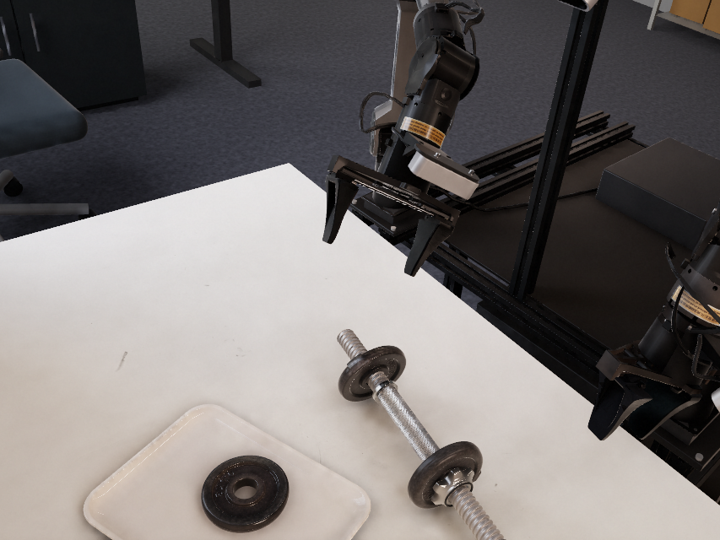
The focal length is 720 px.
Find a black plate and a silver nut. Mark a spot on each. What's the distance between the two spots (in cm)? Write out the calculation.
Black plate: at (221, 499), depth ≈ 77.9 cm
Silver nut: at (455, 477), depth ≈ 76.9 cm
Offset across the image ≈ 25.5 cm
Depth offset = 77.9 − 76.9 = 1.0 cm
Straight-line distance = √(offset across the image² + depth offset²) = √(25.5² + 1.0²) = 25.5 cm
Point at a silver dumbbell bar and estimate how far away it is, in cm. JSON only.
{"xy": [383, 392], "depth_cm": 87.2}
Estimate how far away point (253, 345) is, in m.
0.99
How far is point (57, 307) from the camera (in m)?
1.01
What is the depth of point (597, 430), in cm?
69.5
